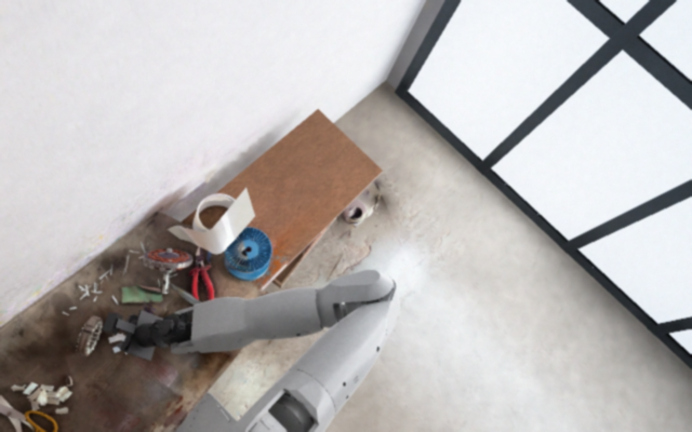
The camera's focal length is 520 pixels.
[request] Between the stator core seen at (x=95, y=325) and the spot at (x=470, y=150), which is at greater depth?
[reply] the spot at (x=470, y=150)
[request] What's the distance from my viewpoint to the spot at (x=638, y=27) (feet)?
[reply] 4.8 feet
[request] what depth is the red handled pliers seen at (x=196, y=270) at
[feet]
[reply] 4.7 feet
[request] Tell me the distance from the camera to the motor stator seen at (x=176, y=257). [feet]
[reply] 4.5 feet
